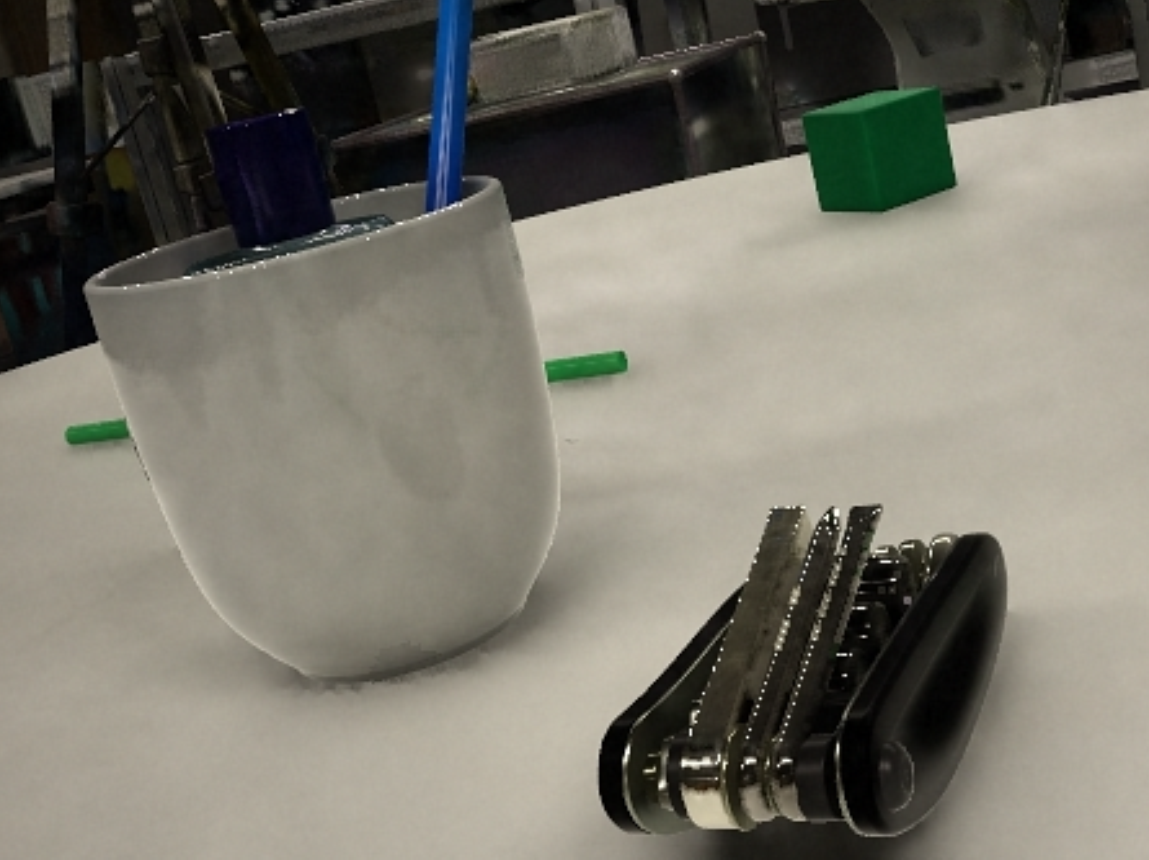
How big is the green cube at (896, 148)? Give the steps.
Physical size ≈ 6.7 cm
Endpoints: (811, 165), (947, 138)
Size in pixels = √((947 − 811)² + (165 − 138)²) = 139 px
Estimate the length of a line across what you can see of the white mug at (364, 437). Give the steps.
Physical size ≈ 8.6 cm
Endpoints: (155, 491), (549, 390)
Size in pixels = √((549 − 155)² + (491 − 390)²) = 407 px
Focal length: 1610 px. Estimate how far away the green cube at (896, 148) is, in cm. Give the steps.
Distance from the camera = focal length × physical size / size in pixels = 1610 × 6.7 / 139 = 77.6 cm
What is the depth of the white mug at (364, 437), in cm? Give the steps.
Distance from the camera = focal length × physical size / size in pixels = 1610 × 8.6 / 407 = 34.0 cm
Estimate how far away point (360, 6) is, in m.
2.072
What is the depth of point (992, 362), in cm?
48.2
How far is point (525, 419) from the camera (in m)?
0.347
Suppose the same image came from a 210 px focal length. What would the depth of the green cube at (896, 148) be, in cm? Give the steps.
Distance from the camera = focal length × physical size / size in pixels = 210 × 6.7 / 139 = 10.1 cm
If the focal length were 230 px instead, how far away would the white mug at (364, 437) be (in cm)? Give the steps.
Distance from the camera = focal length × physical size / size in pixels = 230 × 8.6 / 407 = 4.9 cm
